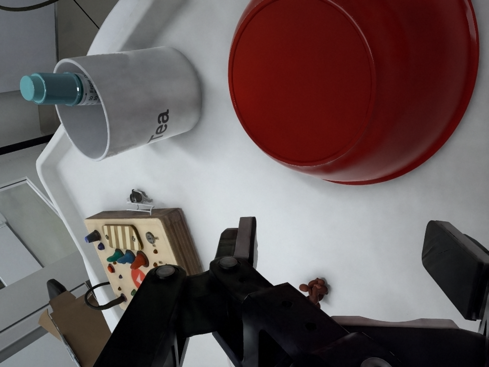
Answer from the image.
Relative to where the gripper currently aims, the white mug lies 129 mm to the left and 39 mm up.
From where the picture was taken, the white mug is about 289 mm away.
Lining up the fingers on the point at (440, 43) means moving them 55 mm to the right and 81 mm up.
The left-right offset of the point at (435, 214) with respect to the end effector is 81 mm to the right.
The point at (208, 209) is positioned to the gripper's left.
Depth-wise, along the approach, the point at (435, 214) lies in front of the fingers by 76 mm.
